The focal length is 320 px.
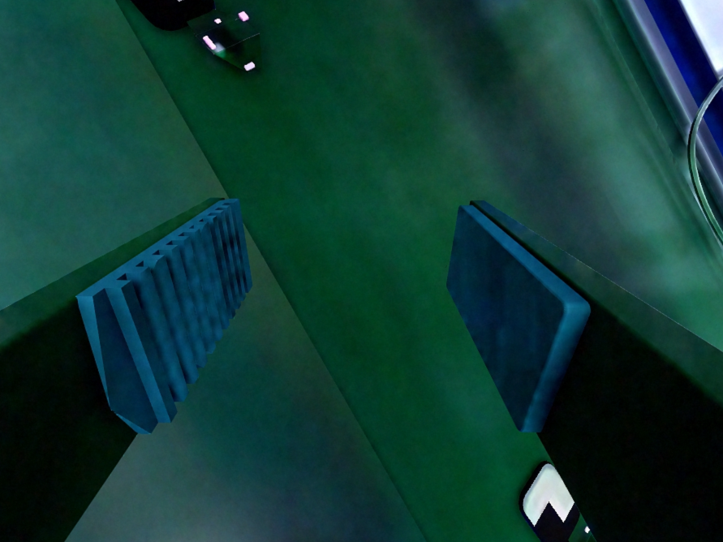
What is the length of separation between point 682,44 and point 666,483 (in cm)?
51.5

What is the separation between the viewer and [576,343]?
40mm

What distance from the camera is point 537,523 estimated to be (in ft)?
0.611

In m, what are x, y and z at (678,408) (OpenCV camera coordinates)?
(0.027, 0.012, 0.028)

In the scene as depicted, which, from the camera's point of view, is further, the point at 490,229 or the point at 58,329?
the point at 490,229

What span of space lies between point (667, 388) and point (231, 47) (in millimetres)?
204

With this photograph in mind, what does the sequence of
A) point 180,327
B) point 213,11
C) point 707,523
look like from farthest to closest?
point 213,11 > point 180,327 > point 707,523

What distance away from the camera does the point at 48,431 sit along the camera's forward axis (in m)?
0.033

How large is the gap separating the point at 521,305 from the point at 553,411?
0.049 feet

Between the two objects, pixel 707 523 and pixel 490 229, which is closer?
pixel 707 523

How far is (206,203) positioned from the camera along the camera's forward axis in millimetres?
73

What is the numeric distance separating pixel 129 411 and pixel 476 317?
0.060m

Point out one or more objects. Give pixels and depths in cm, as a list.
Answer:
- black rounded slab (180, 1): 16.0 cm

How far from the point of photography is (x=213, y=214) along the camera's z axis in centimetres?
6.7

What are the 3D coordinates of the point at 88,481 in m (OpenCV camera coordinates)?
(-0.033, 0.026, 0.038)

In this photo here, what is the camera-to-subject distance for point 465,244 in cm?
7.4

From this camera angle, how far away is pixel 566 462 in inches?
1.65

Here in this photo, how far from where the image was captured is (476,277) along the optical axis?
6.6cm
